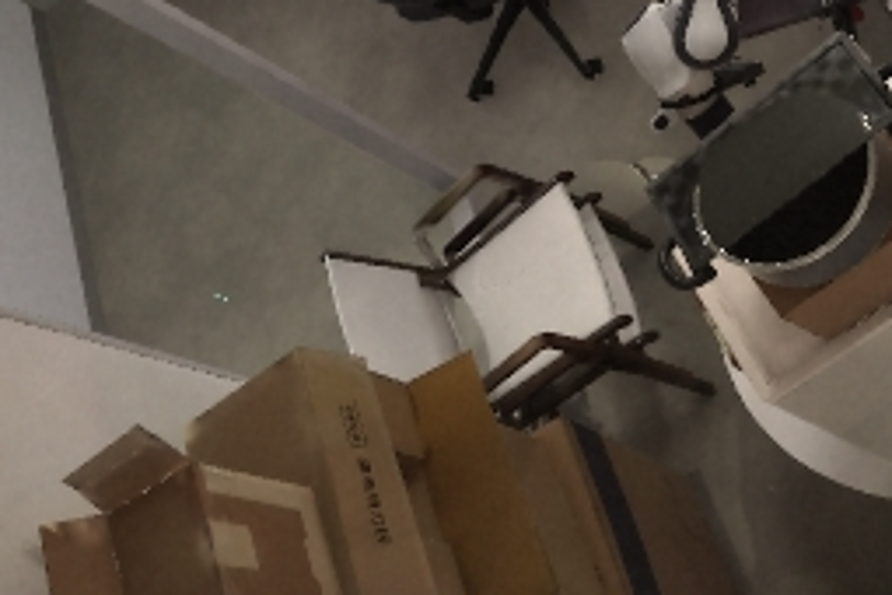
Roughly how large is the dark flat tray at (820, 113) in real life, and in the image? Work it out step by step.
True size ≈ 30.0 cm
Edges: (670, 230), (874, 70)
Size in the image = √((874 − 670)² + (230 − 70)²) = 259 px
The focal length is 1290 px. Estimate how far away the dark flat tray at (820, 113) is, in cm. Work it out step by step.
Distance from the camera = focal length × true size / size in the image = 1290 × 30.0 / 259 = 149.4 cm
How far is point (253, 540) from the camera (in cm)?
202.2
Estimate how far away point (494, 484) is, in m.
2.400
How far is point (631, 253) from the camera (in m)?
3.796
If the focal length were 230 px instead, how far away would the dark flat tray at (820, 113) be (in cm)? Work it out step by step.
Distance from the camera = focal length × true size / size in the image = 230 × 30.0 / 259 = 26.6 cm
